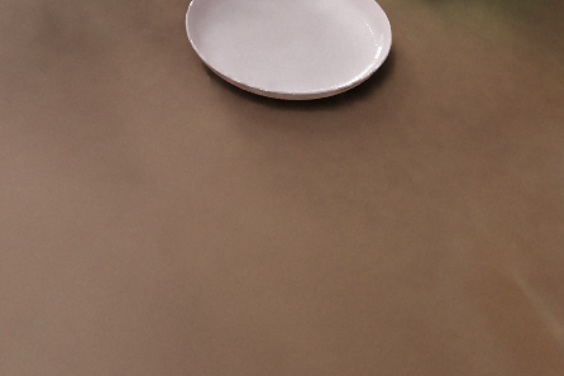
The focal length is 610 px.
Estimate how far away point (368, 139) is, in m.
0.495
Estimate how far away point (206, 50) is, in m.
0.535
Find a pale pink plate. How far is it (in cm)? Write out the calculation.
Pixel: (296, 23)
Edge pixels: (187, 32), (391, 32)
Span in pixels = 391 - 187 = 204 px
Actual span ≈ 18.5 cm
Distance = focal length * actual span / span in pixels = 610 * 18.5 / 204 = 55.3 cm
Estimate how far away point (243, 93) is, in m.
0.514
